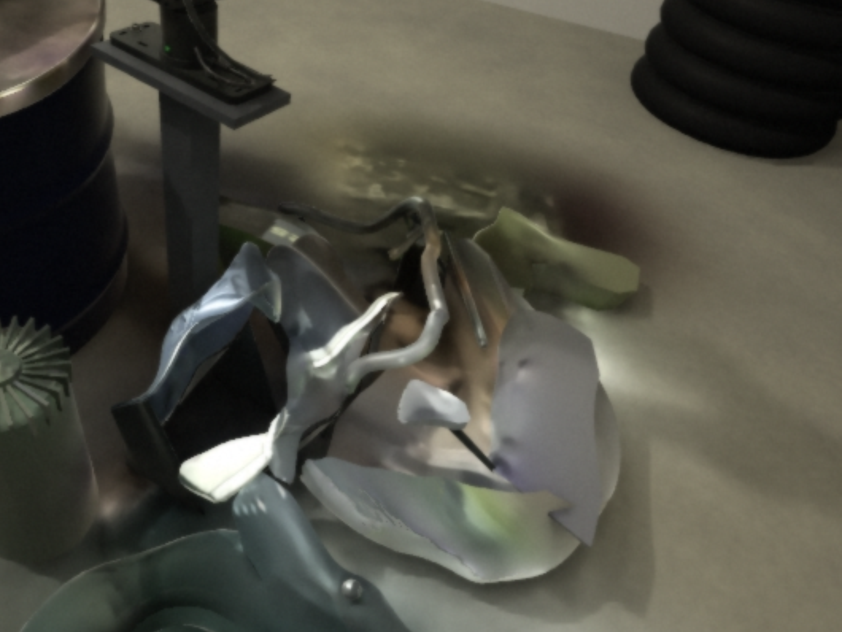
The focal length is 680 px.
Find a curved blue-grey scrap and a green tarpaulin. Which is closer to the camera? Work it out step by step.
Curved blue-grey scrap: at (235, 291), depth ≈ 81.2 cm
Green tarpaulin: at (547, 262), depth ≈ 121.3 cm
Depths: 81.2 < 121.3
Closer: curved blue-grey scrap
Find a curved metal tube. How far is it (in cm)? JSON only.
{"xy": [413, 261], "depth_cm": 113.7}
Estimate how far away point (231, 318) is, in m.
0.899
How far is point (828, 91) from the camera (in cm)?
163.4
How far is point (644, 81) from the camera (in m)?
1.868
